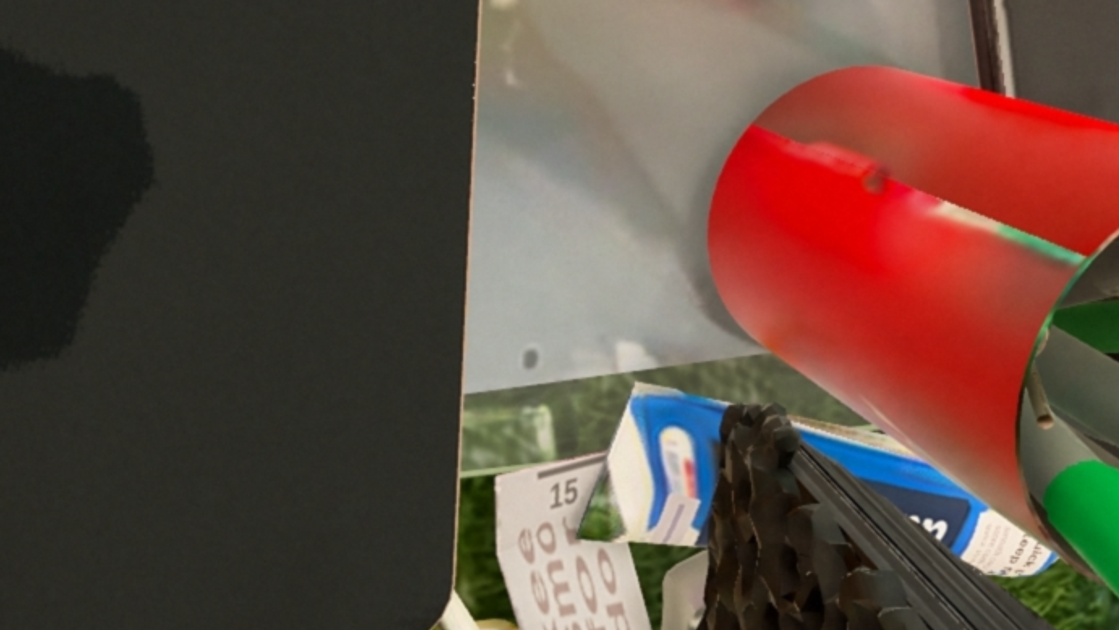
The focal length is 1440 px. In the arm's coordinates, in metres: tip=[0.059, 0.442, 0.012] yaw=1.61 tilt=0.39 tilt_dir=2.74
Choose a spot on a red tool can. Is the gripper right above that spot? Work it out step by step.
Red tool can: pixel (834, 212)
Going straight down, the gripper lands at: (220, 234)
Error right in the picture ≈ 0.117 m
Error up in the picture ≈ -0.016 m
Picture right, in the arm's axes = (cos(yaw), sin(yaw)) = (cos(1.61), sin(1.61)) = (-0.039, 0.999)
Picture up, in the arm's axes = (-sin(yaw), cos(yaw)) = (-0.999, -0.039)
Move = error right · picture right + error up · picture up = 0.117 · (-0.039, 0.999) + (-0.016) · (-0.999, -0.039) = (0.011, 0.118) m
Goal = tip + move = (0.059, 0.442) + (0.011, 0.118) = (0.070, 0.560) m
Distance to move = √(0.011² + 0.118²) = 0.119 m
Lined up (within 0.02 m)? 0.119 ≥ 0.02, so no
